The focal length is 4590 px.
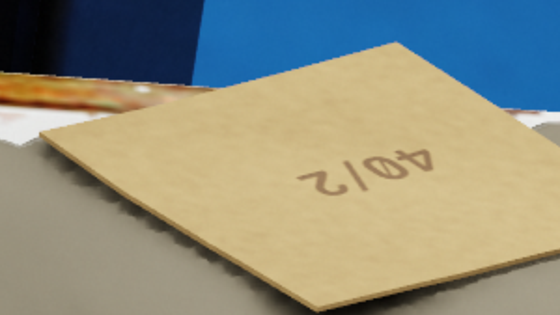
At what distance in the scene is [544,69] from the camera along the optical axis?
2585 millimetres

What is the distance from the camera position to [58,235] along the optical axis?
0.978 metres

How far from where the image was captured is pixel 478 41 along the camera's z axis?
2600 mm

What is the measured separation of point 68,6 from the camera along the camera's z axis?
1.512 m

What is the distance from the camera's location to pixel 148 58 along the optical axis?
158.1 centimetres

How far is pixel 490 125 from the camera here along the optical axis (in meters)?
1.046

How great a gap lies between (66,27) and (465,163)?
503 millimetres

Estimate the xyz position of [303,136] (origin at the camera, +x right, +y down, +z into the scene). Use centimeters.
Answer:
(0.5, -0.5, 103.0)

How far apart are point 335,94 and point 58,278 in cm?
11.1

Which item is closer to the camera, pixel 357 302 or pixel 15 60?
pixel 357 302

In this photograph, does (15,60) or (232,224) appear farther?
(15,60)

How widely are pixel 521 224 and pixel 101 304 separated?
102 millimetres

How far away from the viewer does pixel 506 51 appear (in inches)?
102.21

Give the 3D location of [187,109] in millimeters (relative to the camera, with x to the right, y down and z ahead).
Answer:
(-21, -11, 1034)

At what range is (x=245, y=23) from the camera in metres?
2.583

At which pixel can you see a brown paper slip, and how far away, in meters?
[318,183], 1.010 meters

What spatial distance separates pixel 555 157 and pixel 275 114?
0.064 metres
